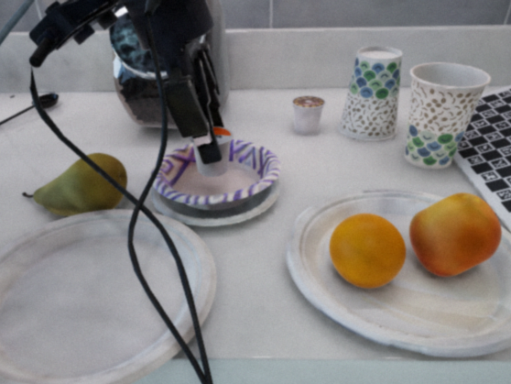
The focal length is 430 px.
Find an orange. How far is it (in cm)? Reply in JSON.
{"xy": [354, 257], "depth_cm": 36.4}
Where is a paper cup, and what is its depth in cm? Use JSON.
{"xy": [442, 130], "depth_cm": 51.3}
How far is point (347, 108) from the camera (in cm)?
62.1
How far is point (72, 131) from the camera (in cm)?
67.1
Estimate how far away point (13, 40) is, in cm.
75.6
